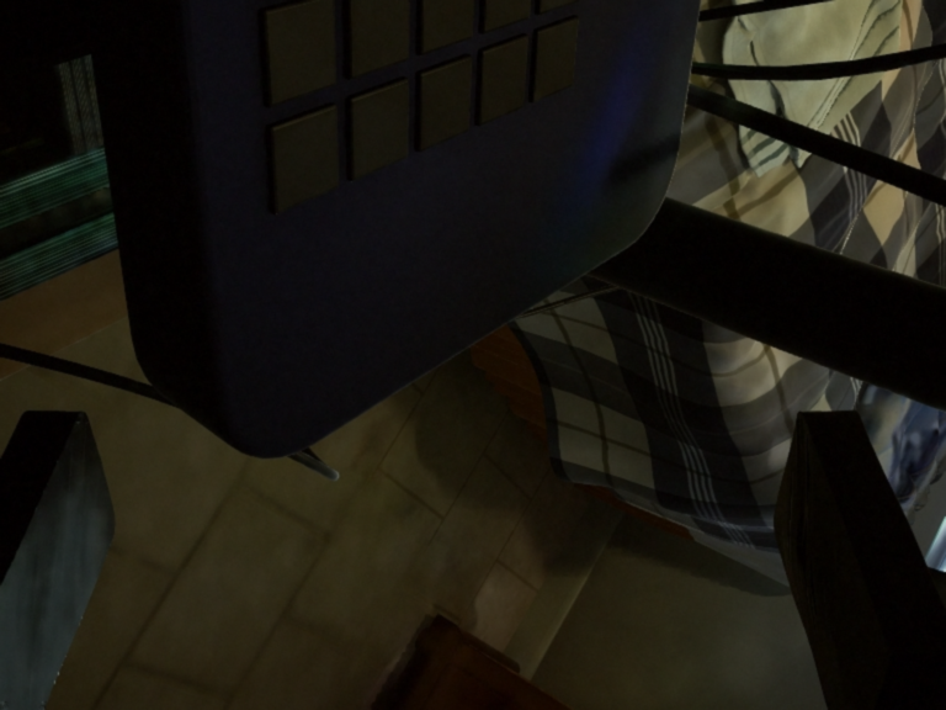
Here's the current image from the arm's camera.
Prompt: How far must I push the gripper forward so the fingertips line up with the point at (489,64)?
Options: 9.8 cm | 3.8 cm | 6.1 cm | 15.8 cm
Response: 9.8 cm

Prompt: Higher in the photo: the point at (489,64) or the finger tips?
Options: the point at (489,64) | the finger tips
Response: the point at (489,64)

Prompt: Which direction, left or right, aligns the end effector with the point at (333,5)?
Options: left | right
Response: left

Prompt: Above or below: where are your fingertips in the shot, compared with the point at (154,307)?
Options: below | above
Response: below

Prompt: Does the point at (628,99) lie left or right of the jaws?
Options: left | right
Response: right

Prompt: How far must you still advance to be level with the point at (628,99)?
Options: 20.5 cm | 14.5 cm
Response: 14.5 cm

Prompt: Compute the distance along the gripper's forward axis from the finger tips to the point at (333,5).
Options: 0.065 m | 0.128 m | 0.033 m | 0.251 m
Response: 0.065 m

